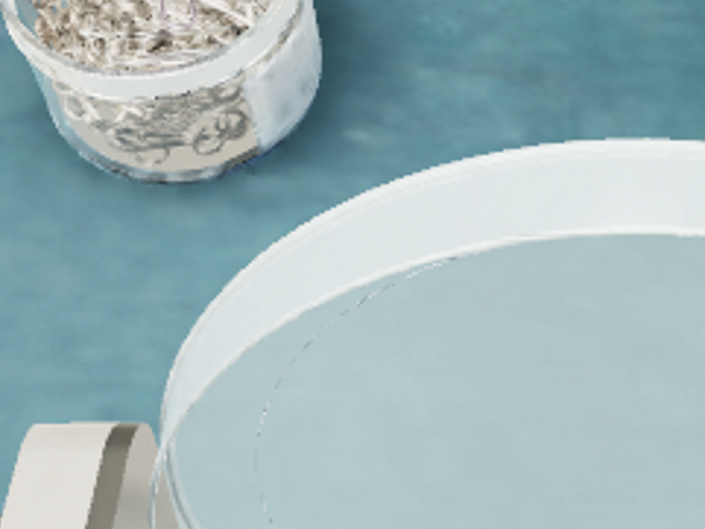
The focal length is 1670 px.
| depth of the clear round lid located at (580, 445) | 11 cm |
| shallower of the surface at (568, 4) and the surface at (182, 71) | The surface at (182, 71) |
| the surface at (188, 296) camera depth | 33 cm |
